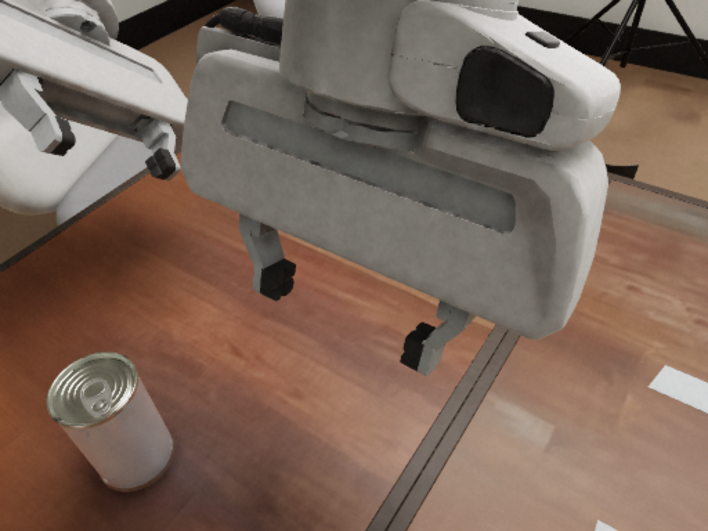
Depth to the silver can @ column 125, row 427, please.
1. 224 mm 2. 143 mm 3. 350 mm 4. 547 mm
3.
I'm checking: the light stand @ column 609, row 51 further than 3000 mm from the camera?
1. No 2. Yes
1.
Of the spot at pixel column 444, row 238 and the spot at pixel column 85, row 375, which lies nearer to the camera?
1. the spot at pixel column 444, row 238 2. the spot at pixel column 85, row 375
1.
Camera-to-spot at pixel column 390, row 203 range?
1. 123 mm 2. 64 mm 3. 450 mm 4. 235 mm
4.
